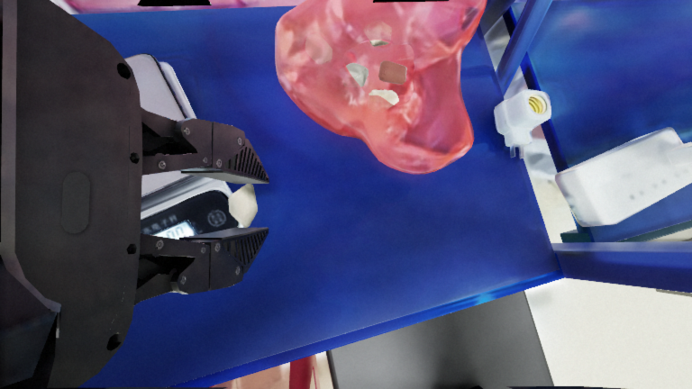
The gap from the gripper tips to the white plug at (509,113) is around thirty-two centimetres.
